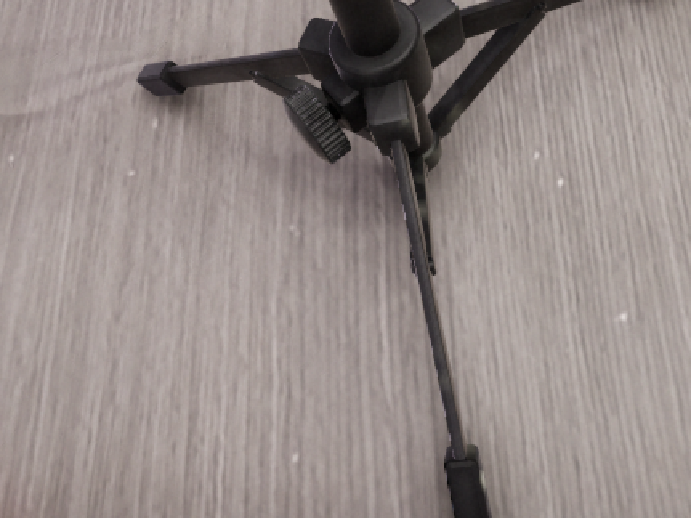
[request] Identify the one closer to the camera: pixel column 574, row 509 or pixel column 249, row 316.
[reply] Pixel column 574, row 509.
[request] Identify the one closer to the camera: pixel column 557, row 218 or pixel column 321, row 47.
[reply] Pixel column 321, row 47.
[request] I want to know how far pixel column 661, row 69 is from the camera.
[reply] Approx. 25.0 cm.
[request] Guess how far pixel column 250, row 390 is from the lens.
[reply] Approx. 24.7 cm.
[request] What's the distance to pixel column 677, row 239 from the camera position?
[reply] Approx. 23.1 cm.
